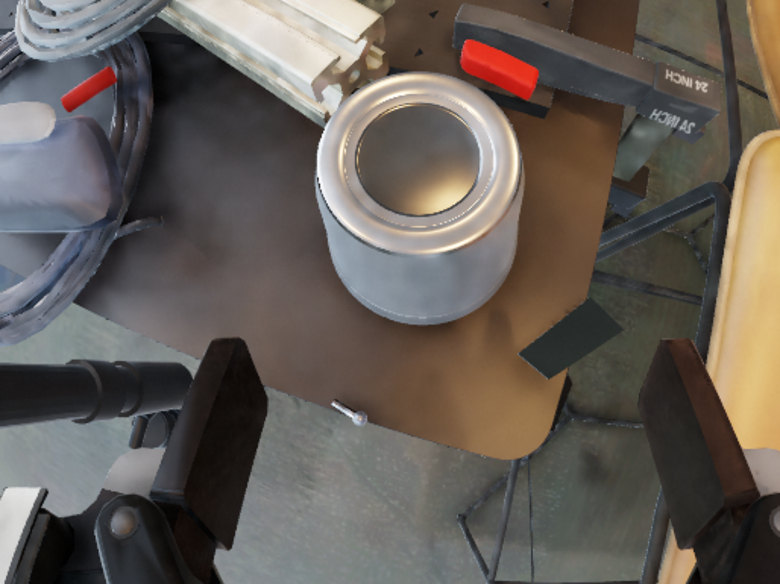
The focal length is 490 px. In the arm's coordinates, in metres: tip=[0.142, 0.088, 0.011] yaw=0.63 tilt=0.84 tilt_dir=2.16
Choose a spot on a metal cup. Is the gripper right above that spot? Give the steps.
Metal cup: pixel (395, 176)
Going straight down, the gripper lands at: (444, 347)
Gap right in the picture: about -0.015 m
Gap up in the picture: about 0.043 m
Picture right, in the arm's axes = (cos(yaw), sin(yaw)) = (cos(0.63), sin(0.63)) = (0.808, 0.589)
Picture up, in the arm's axes = (-sin(yaw), cos(yaw)) = (-0.589, 0.808)
Move = gap right * picture right + gap up * picture up = -0.015 * (0.808, 0.589) + 0.043 * (-0.589, 0.808) = (-0.037, 0.026) m
Target = tip + move = (0.142, 0.088) + (-0.037, 0.026) = (0.105, 0.114) m
Length of the move = sqrt((-0.037)^2 + 0.026^2) = 0.045 m
Lined up (within 0.02 m)? 0.045 >= 0.02, so no
